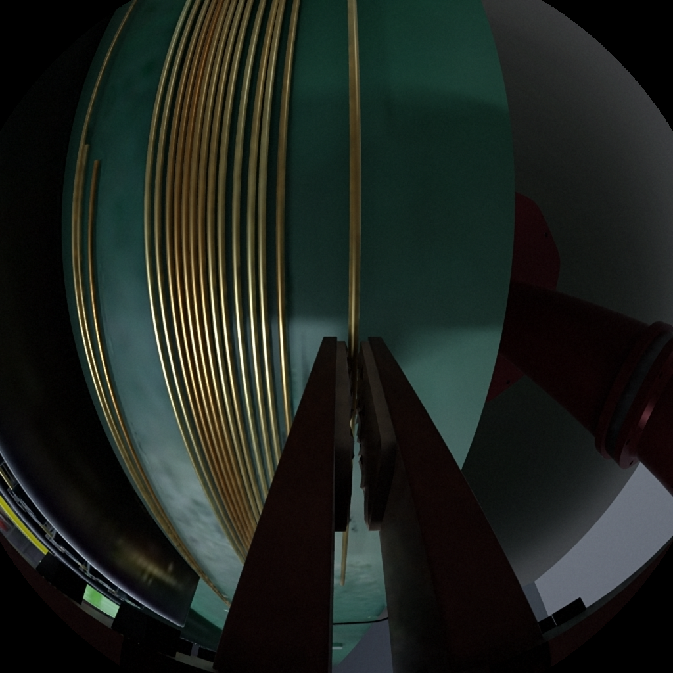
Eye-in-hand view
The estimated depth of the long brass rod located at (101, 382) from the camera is 9.4 centimetres.
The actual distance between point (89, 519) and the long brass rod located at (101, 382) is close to 8.0 centimetres.
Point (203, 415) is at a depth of 9.6 centimetres.
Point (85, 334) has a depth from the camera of 8.4 centimetres.
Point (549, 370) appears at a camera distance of 23.1 centimetres.
